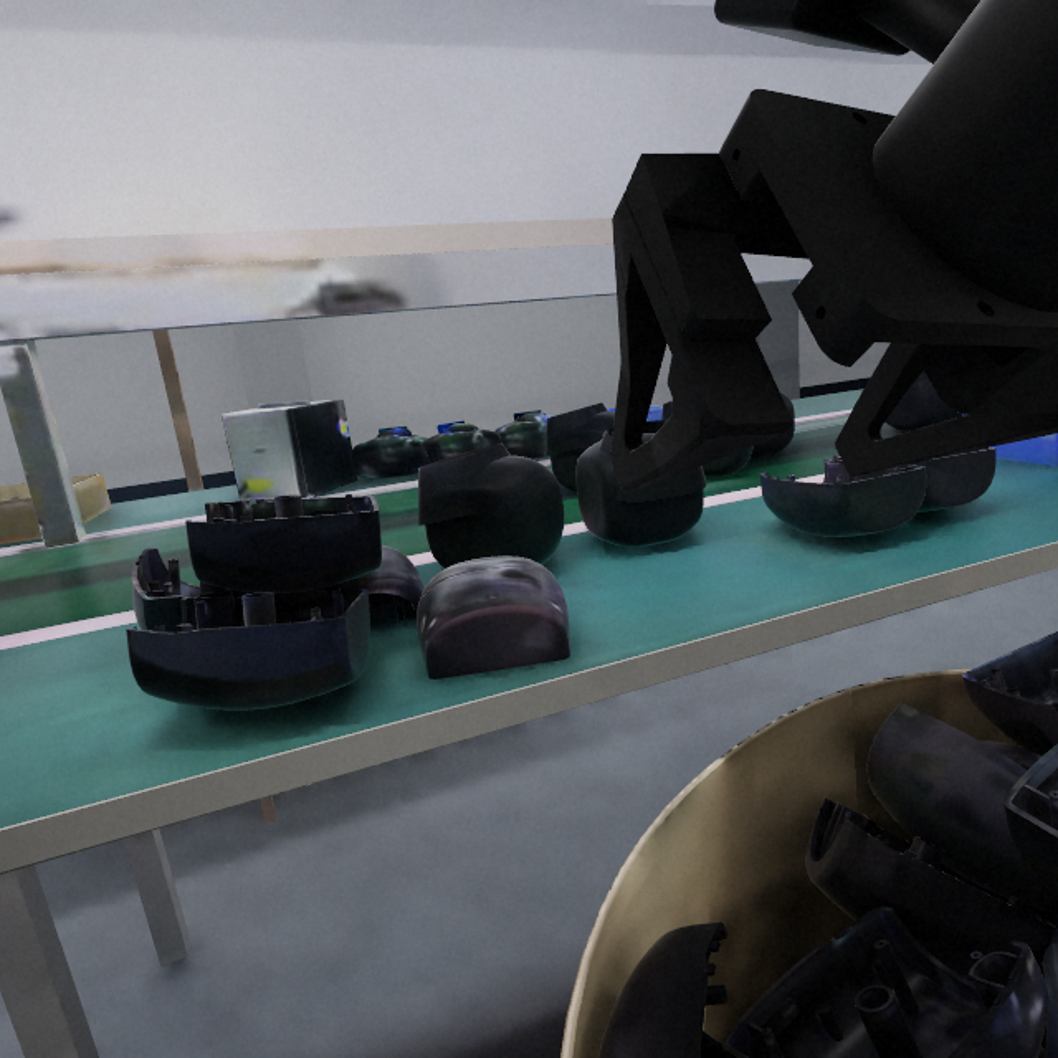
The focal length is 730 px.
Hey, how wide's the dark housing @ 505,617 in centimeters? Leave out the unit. 10.1
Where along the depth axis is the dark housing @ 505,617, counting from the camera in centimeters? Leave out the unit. 45.9
